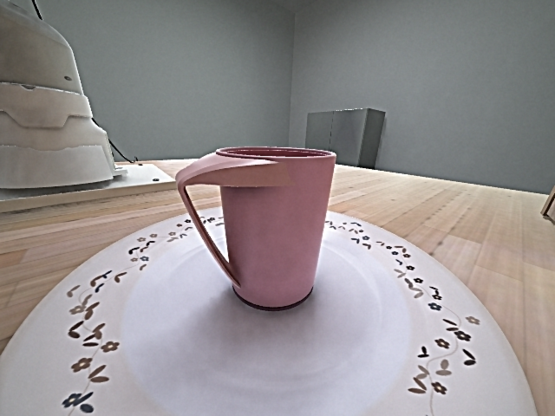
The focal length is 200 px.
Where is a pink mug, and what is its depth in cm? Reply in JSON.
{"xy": [257, 196], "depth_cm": 10.1}
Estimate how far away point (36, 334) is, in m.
0.094
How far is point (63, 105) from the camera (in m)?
0.309
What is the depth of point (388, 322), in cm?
12.3
